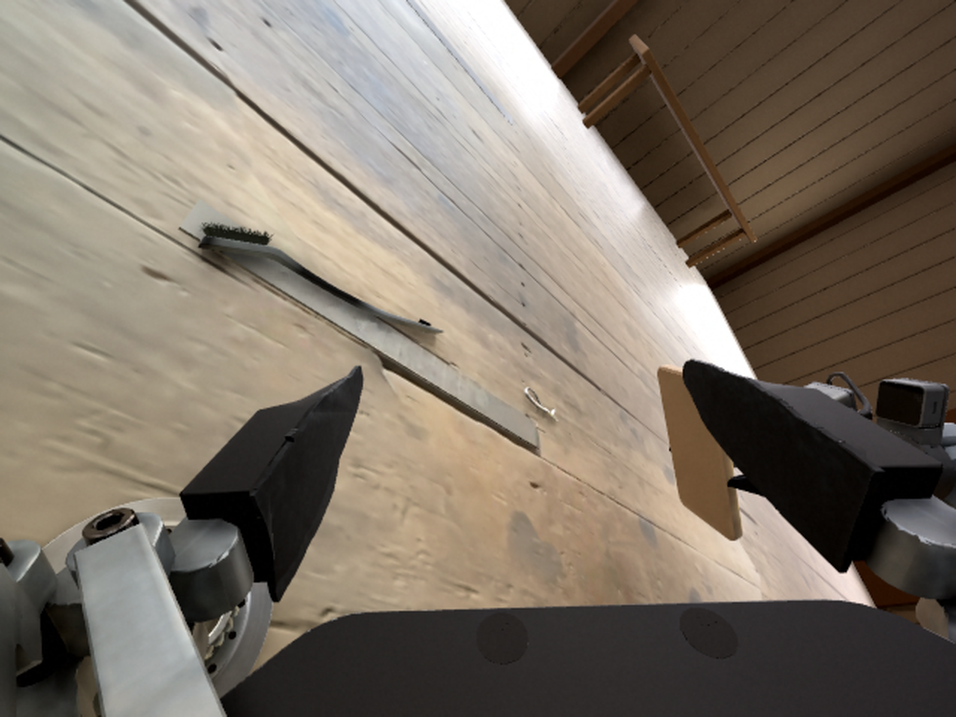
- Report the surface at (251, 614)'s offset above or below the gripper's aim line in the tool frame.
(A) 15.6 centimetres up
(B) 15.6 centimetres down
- (B)
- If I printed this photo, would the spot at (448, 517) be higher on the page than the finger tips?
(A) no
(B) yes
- (A)
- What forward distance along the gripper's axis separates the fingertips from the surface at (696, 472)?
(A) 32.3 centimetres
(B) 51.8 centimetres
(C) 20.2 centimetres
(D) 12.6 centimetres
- (C)
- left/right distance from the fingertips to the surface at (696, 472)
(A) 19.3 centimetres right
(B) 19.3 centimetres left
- (A)
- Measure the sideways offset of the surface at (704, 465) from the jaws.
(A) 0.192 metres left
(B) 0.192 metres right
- (B)
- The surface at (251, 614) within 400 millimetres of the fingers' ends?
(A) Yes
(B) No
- (A)
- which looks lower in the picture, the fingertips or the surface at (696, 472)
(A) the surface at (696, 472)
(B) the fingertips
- (A)
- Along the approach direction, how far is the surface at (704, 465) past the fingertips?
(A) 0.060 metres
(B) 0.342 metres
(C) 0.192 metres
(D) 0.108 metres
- (C)
